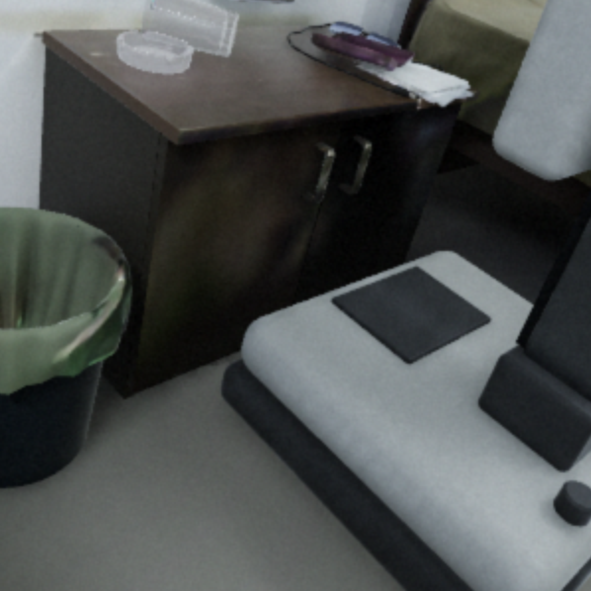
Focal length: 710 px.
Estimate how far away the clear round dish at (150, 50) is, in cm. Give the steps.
Actual size ≈ 9.4 cm
Edge pixels: (116, 44), (191, 59)
Size in pixels = √((191 - 116)² + (59 - 44)²) = 76 px
Distance = focal length × actual size / size in pixels = 710 × 9.4 / 76 = 87.8 cm
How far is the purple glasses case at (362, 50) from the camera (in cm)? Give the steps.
Actual size ≈ 15.7 cm
Edge pixels: (310, 35), (406, 63)
Size in pixels = √((406 - 310)² + (63 - 35)²) = 100 px
Distance = focal length × actual size / size in pixels = 710 × 15.7 / 100 = 111.5 cm
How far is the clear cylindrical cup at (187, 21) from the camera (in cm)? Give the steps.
Actual size ≈ 13.0 cm
Edge pixels: (144, 8), (235, 37)
Size in pixels = √((235 - 144)² + (37 - 8)²) = 96 px
Distance = focal length × actual size / size in pixels = 710 × 13.0 / 96 = 96.1 cm
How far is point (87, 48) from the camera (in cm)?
92.1
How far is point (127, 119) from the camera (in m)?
0.844
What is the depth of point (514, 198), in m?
1.949
